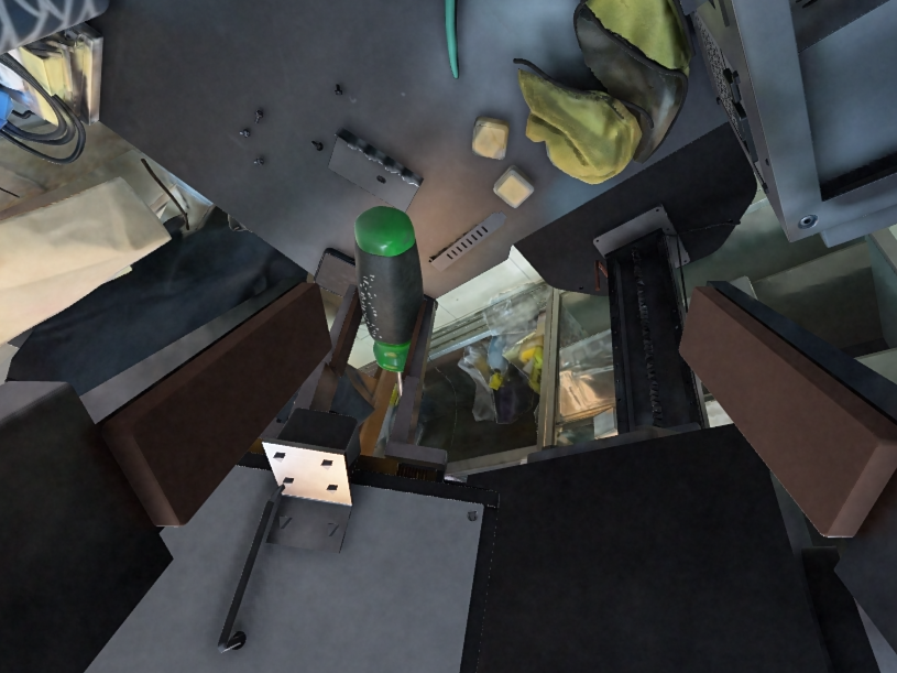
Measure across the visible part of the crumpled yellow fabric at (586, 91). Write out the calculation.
Real size ≈ 12.5 cm
Opposite edges: (527, 103), (688, 73)
Apparent size = √((688 − 527)² + (103 − 73)²) = 164 px
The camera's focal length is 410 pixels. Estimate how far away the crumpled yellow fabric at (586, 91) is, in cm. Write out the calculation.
Depth = focal length × real size / apparent size = 410 × 12.5 / 164 = 31.2 cm
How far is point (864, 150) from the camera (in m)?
0.192
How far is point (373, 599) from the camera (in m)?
0.149
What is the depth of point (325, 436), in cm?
14.2
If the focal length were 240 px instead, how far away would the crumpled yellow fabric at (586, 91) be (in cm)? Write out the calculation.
Depth = focal length × real size / apparent size = 240 × 12.5 / 164 = 18.3 cm
